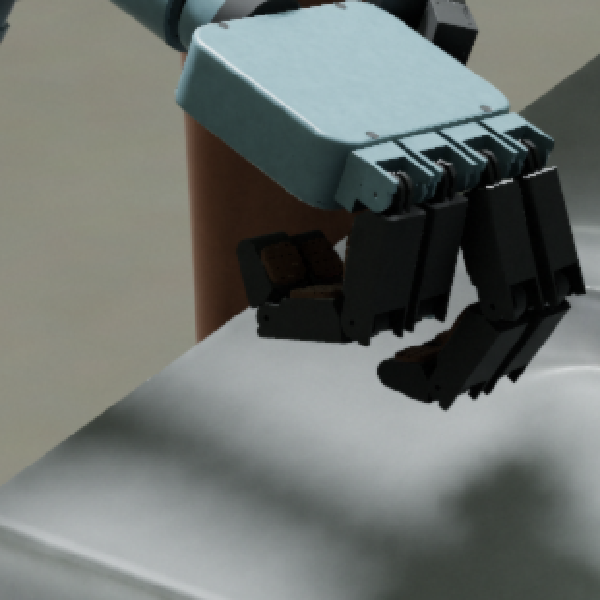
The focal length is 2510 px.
farther from camera (the spot at [180, 35] vs the spot at [194, 175]) ... The spot at [194, 175]
the spot at [264, 12] camera distance ... 99 centimeters
camera depth of the spot at [504, 130] ... 97 centimeters
